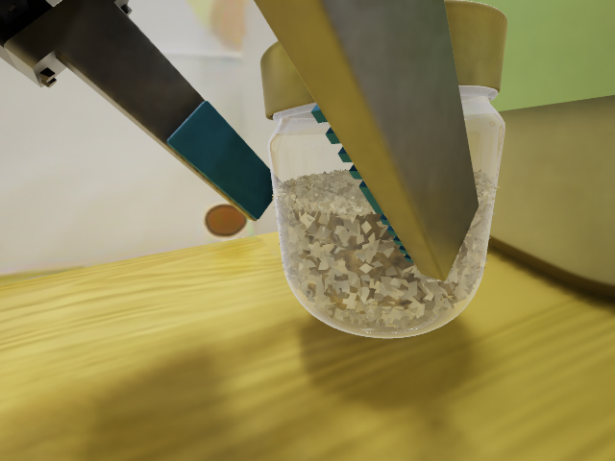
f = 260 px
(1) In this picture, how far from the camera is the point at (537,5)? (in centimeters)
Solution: The depth of the point at (537,5) is 13.4 centimetres.
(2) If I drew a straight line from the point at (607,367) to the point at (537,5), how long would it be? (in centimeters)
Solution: The Euclidean distance from the point at (607,367) to the point at (537,5) measures 17.6 centimetres.
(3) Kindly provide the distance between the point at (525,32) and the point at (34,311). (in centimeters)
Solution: The segment joining the point at (525,32) and the point at (34,311) has a length of 35.8 centimetres.
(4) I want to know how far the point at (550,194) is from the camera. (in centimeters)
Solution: Relative to the camera, the point at (550,194) sits at a depth of 15.6 centimetres.
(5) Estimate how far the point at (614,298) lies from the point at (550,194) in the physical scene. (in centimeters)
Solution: In the real scene, the point at (550,194) and the point at (614,298) are separated by 6.6 centimetres, point to point.
